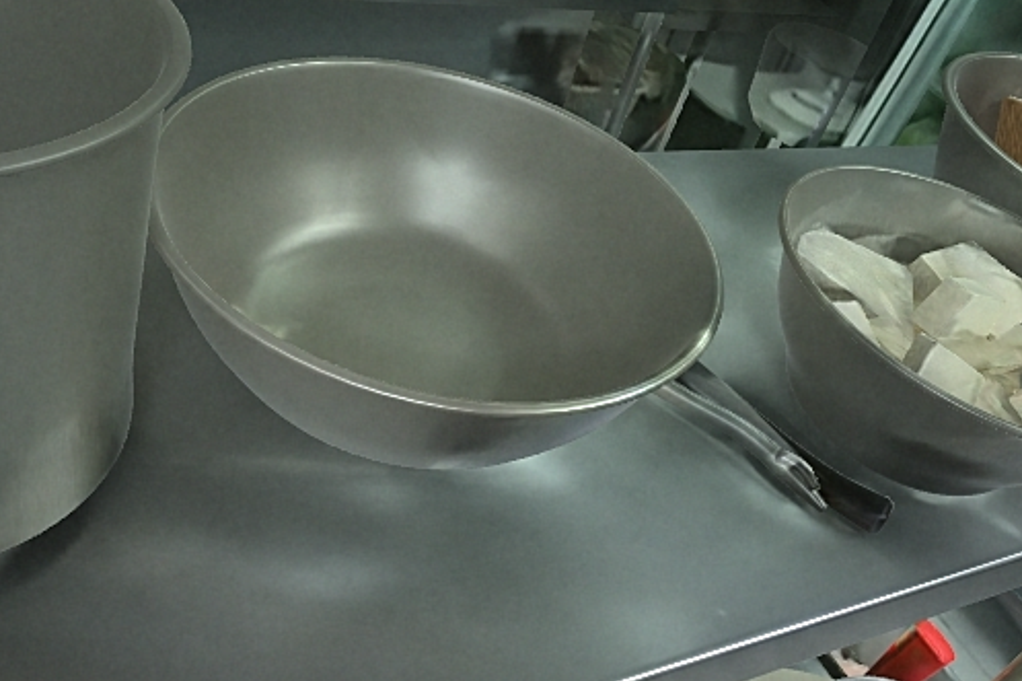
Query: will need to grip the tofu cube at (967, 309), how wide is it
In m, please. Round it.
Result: 0.03
